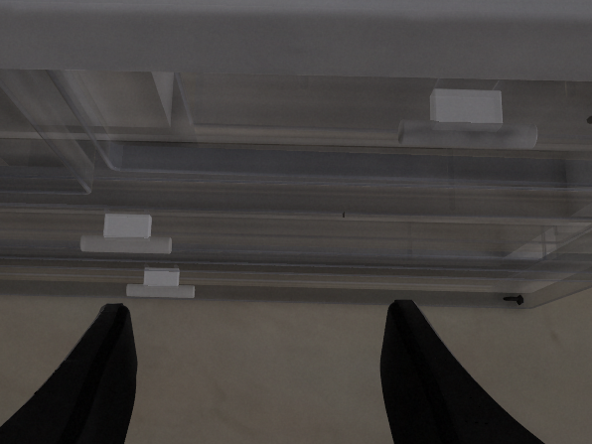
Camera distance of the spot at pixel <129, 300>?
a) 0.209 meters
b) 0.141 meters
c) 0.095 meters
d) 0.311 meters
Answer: d
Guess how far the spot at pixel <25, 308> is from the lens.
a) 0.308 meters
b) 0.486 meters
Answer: a
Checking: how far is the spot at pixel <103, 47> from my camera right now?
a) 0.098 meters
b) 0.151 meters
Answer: a
